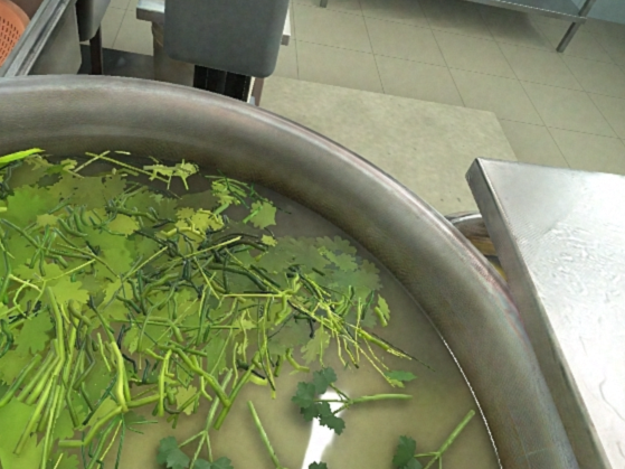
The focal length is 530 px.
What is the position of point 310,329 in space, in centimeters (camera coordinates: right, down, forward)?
(-0.2, 7.5, 42.6)

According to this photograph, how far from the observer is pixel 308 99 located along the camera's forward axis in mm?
2250

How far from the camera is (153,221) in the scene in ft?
1.501

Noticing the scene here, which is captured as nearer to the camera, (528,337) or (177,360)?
(177,360)

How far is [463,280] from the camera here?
45.3 cm

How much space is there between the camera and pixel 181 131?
0.510m

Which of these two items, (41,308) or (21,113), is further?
(21,113)

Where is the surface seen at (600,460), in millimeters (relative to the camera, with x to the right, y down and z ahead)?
(169, 132, 325)

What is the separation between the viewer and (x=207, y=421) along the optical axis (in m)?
0.359

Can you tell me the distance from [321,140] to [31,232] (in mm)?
266

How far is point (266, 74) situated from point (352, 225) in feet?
1.244

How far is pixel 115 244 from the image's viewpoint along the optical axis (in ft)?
1.420

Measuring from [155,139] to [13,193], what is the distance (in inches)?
5.32

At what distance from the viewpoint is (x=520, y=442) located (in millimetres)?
391

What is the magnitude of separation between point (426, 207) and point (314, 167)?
111 millimetres

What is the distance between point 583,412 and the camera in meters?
0.342

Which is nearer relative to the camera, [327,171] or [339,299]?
[339,299]
